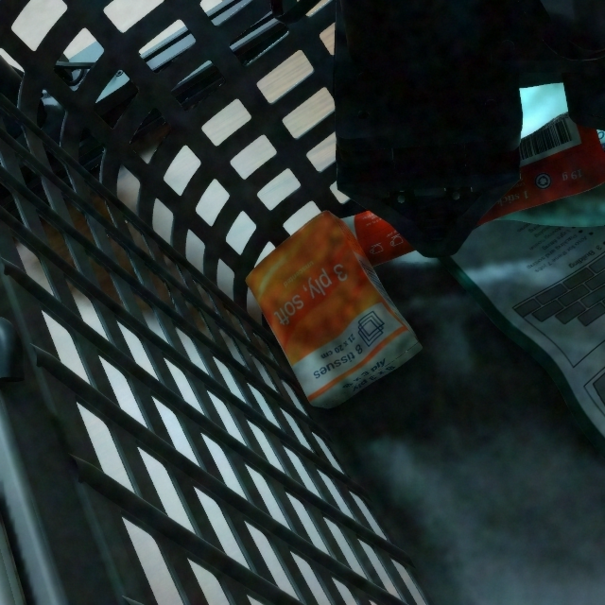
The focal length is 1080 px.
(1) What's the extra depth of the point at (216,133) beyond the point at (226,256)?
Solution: Along the optical axis, the point at (216,133) is offset behind the point at (226,256) by 19.9 cm.
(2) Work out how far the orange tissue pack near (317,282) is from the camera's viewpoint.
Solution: The camera depth at the orange tissue pack near (317,282) is 47.5 cm.
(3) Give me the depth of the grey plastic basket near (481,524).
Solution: The camera is separated from the grey plastic basket near (481,524) by 41.8 cm.
